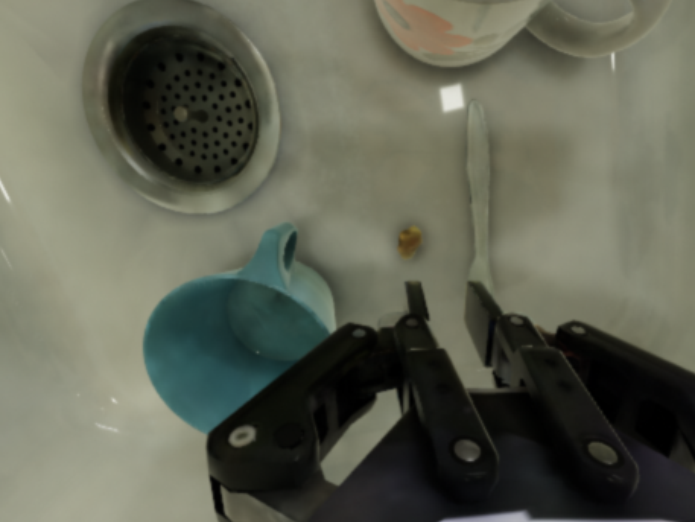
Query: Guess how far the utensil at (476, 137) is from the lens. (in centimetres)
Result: 19.2
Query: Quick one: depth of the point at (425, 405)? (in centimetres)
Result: 7.9
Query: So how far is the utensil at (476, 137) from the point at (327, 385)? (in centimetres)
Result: 15.8
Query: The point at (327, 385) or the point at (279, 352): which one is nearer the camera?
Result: point at (327, 385)
